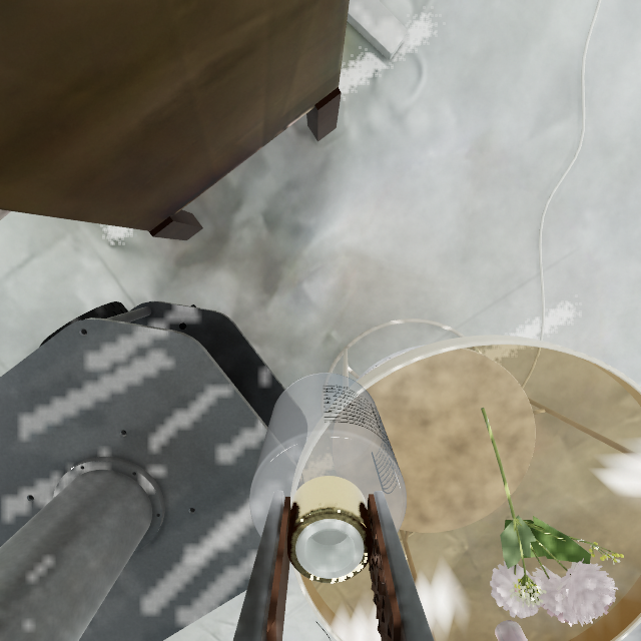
Now find how far the spot at column 464, row 106 is from the translucent blue-grey bottle @ column 322, row 429. Give it in centimetres. Write numbers in words.

Ninety-six centimetres.

I'm trying to figure out if the translucent blue-grey bottle @ column 322, row 429 or the pale pink flowers @ column 573, row 598 is closer to the camera. Which?

The translucent blue-grey bottle.

How much larger is the depth of the spot at column 464, row 106 than that of the spot at column 92, row 399 in centimetres? Write numbers in words.

Twenty-six centimetres.

